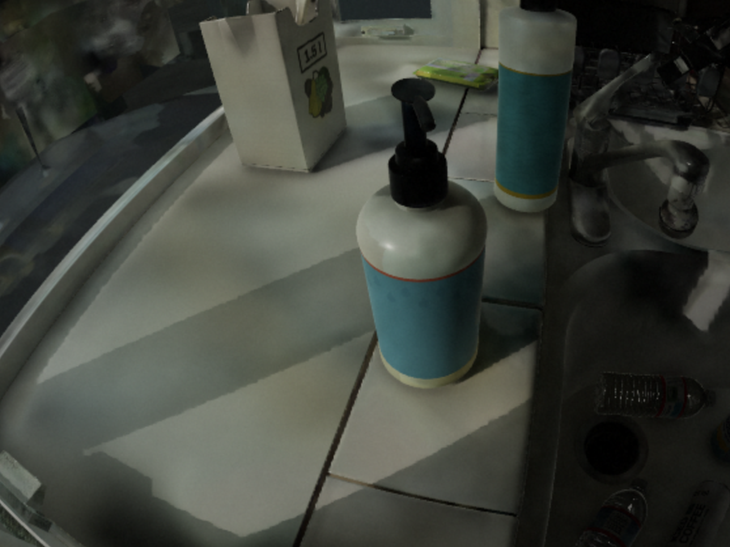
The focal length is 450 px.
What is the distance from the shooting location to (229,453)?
0.848 ft

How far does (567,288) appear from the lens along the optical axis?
1.403ft

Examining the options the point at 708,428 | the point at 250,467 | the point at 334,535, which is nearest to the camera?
the point at 334,535

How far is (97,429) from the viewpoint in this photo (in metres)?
0.277

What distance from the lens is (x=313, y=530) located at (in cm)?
22.1

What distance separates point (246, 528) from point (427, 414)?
130mm

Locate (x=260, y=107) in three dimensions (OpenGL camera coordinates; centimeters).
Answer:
(-10.7, 16.8, -42.5)

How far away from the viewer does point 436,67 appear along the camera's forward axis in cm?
61.1

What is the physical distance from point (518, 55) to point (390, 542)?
0.329m

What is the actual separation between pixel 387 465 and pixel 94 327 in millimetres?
286

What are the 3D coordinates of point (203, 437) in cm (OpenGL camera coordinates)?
(-10.7, -10.8, -26.8)

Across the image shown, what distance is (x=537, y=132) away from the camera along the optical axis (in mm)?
321

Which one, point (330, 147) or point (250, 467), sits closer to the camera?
point (250, 467)

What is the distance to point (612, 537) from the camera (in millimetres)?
397

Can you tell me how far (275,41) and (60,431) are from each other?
1.237 feet

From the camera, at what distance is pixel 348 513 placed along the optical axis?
0.742 feet

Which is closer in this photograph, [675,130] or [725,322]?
[725,322]
